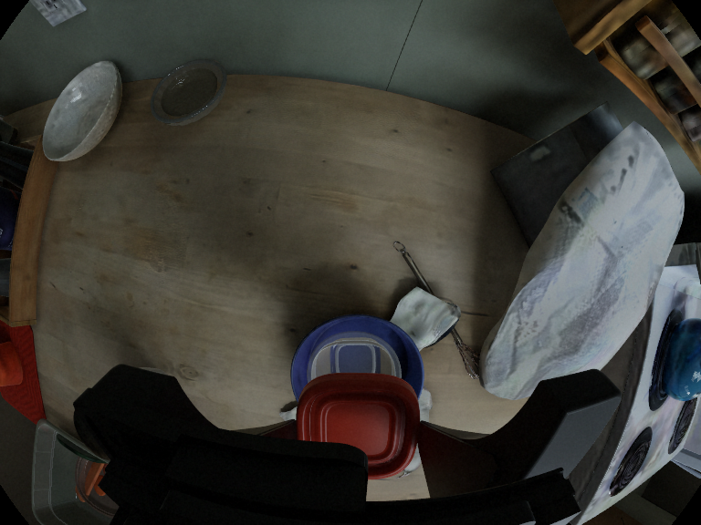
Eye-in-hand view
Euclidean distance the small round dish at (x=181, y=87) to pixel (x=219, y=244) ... 209 millimeters
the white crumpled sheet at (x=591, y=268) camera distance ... 184 millimeters
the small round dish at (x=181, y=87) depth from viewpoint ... 259 millimeters
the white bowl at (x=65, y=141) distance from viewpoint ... 228 millimeters
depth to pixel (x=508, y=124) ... 314 millimeters
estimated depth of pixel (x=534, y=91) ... 236 millimeters
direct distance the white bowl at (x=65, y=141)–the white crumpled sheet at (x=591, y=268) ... 628 millimeters
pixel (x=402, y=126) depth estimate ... 289 millimeters
